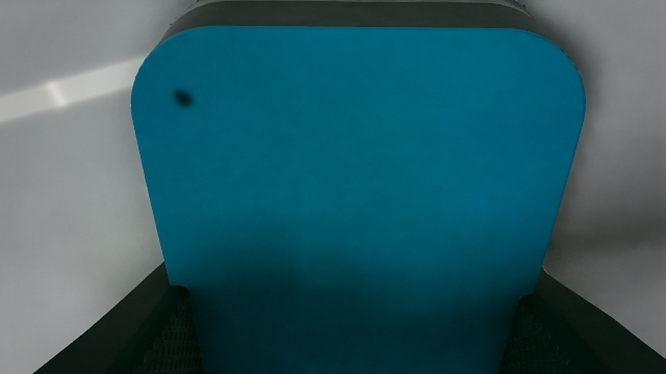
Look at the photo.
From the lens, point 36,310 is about 10 centimeters away.
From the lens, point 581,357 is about 6 centimeters away.
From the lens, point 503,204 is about 6 centimeters away.
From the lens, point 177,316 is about 7 centimeters away.
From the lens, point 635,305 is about 10 centimeters away.
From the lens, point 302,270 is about 7 centimeters away.
